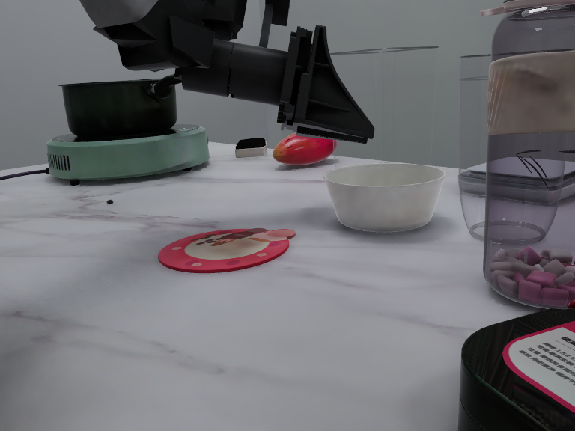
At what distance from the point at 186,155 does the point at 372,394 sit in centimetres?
67.7

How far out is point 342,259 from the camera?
1.425 feet

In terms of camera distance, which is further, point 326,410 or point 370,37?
point 370,37

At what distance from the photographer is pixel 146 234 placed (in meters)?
0.539

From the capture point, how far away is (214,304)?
1.192 ft

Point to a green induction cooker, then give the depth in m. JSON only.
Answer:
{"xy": [144, 159], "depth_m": 0.825}

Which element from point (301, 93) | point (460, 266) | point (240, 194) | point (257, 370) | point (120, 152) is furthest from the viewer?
point (120, 152)

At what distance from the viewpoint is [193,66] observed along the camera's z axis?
0.516 m

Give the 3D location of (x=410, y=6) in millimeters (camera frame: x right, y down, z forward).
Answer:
(372, -632, 1612)

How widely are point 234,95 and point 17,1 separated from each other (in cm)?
139.5

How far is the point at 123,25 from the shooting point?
0.493 m

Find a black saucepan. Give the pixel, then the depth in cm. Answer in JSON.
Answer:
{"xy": [127, 102], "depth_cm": 84.5}

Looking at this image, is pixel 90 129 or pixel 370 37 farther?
pixel 370 37

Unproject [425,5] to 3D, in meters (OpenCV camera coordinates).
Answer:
(0.407, -0.619, 1.573)

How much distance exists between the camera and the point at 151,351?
0.305 metres

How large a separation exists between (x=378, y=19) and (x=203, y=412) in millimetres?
1669

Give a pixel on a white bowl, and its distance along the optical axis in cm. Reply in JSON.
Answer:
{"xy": [364, 199], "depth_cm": 48.1}

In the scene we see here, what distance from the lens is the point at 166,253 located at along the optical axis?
18.36 inches

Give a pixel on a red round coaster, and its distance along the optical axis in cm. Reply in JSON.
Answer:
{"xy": [242, 244], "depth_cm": 47.8}

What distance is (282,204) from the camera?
2.057 ft

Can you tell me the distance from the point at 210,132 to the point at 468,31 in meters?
1.034
